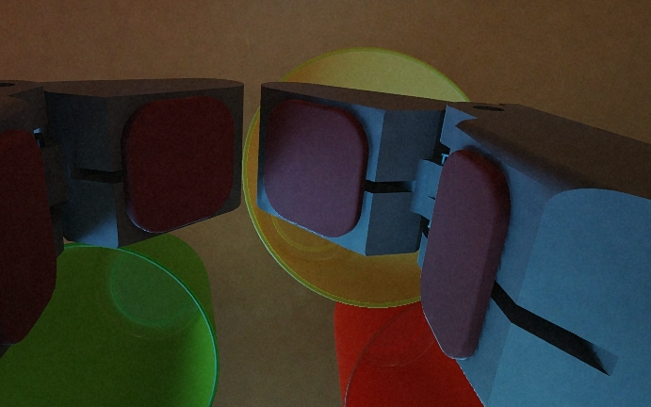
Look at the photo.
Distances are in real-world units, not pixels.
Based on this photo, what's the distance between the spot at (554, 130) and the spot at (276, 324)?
17.8 centimeters.
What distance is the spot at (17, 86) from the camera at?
8.3 centimeters.
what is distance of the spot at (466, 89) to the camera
23.0 centimeters.
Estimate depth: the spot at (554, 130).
7.9 centimeters.
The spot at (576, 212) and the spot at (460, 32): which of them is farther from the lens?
The spot at (460, 32).
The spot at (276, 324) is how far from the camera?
22.9 centimeters.
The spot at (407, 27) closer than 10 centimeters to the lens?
No.
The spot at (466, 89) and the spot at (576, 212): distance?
19.0 centimeters.
